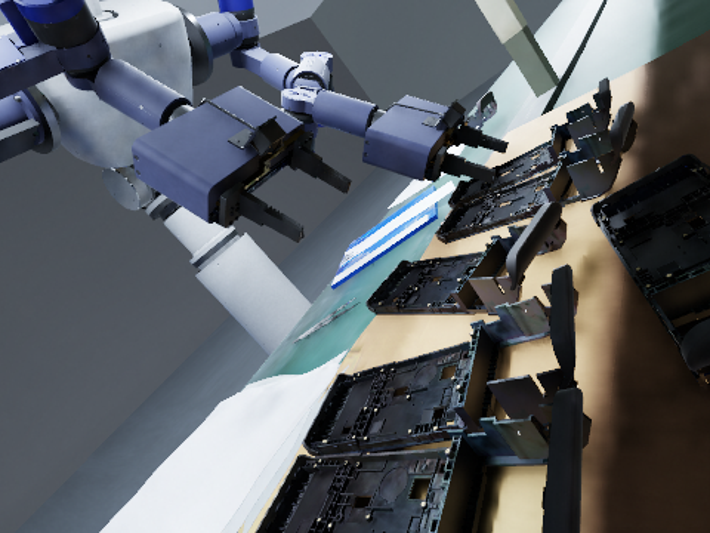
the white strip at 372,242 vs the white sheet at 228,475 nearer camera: The white sheet
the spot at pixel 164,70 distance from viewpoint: 89.6 cm
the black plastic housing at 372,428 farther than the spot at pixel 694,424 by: 12.9 cm
